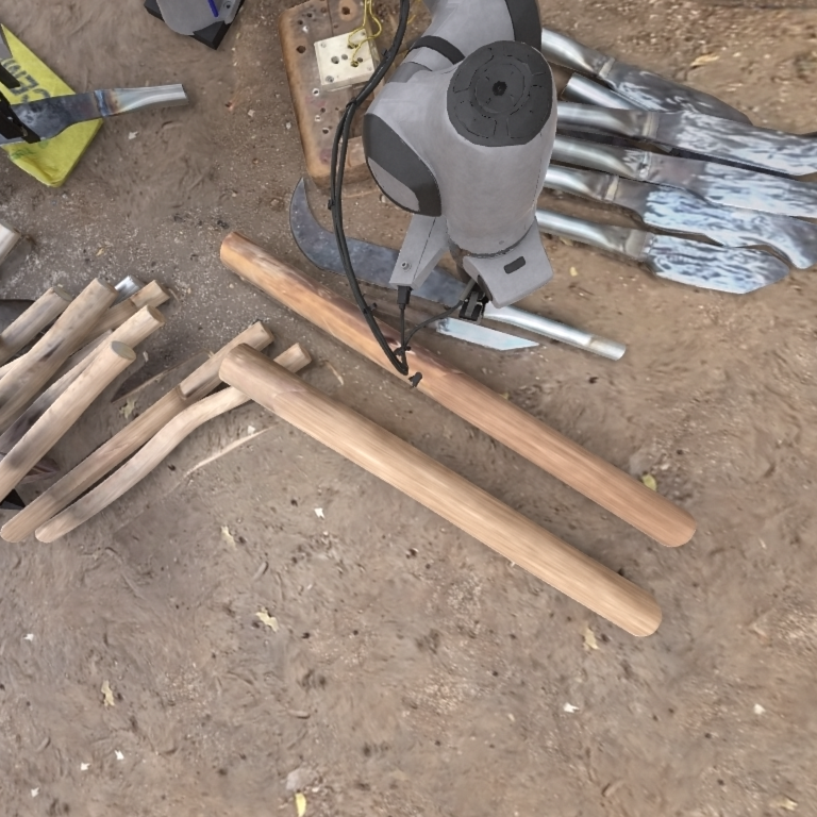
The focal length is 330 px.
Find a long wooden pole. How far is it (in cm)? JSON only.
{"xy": [280, 284], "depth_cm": 54.9}
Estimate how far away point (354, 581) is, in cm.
60.0
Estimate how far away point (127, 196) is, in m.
0.660
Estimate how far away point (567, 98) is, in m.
0.555
